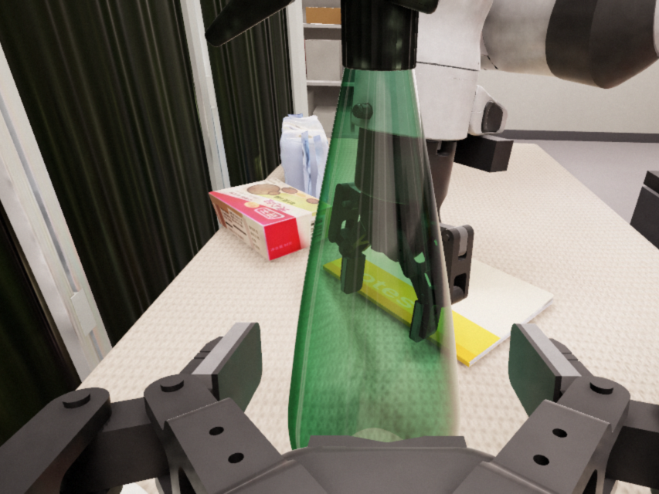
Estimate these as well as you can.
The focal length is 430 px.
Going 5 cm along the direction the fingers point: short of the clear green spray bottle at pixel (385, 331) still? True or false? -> false
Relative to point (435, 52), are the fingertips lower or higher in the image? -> In the image, the fingertips appear lower than point (435, 52).
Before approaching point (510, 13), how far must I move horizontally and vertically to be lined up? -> 8.6 cm to the right and 15.8 cm up to line up with point (510, 13).
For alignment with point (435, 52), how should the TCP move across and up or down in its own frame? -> The sideways and vertical offset from the gripper's axis to point (435, 52) is 3.2 cm to the right and 12.6 cm up.
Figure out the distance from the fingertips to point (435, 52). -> Roughly 19.4 cm.
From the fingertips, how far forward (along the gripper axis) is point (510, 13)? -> Point (510, 13): 18.0 cm.
